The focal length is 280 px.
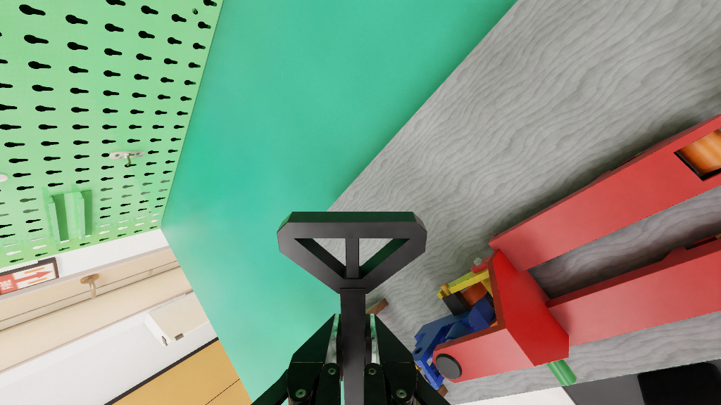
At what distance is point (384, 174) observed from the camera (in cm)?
34.5

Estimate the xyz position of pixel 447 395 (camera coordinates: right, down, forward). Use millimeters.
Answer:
(114, 253, 362)

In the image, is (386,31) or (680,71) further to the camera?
(386,31)

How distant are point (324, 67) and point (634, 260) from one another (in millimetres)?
460

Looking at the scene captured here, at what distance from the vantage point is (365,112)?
1.431 ft

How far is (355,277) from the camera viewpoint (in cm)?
12.8

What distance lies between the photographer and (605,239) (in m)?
0.231

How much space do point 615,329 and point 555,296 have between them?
0.048 metres

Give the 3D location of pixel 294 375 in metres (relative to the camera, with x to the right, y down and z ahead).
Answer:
(-0.025, 0.066, 0.106)

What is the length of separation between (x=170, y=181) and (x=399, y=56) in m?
0.901

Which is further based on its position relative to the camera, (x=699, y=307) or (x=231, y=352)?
(x=231, y=352)

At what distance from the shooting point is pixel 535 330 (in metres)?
0.208

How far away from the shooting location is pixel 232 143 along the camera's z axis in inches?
26.74

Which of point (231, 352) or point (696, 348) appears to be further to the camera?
point (231, 352)

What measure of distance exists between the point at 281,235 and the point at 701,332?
0.317 metres

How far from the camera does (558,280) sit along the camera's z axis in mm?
258

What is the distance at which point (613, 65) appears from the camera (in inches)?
8.12
